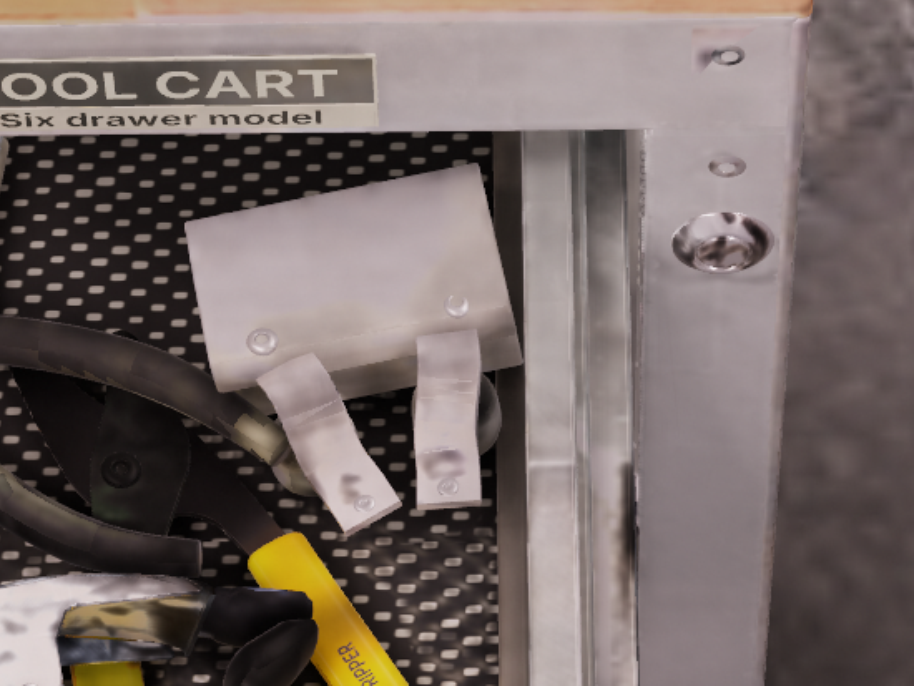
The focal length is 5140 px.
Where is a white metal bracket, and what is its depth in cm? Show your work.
Location: (296, 338)
Endpoints: (217, 389), (514, 327)
Span in the image = sqrt((514 - 217)**2 + (389 - 327)**2) = 303 px
Physical span ~ 6.4 cm
Distance = focal length * physical span / span in the image = 5140 * 6.4 / 303 = 108.6 cm
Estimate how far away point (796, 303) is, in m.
2.029
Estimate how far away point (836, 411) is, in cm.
199.8
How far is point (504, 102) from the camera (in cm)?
106.4
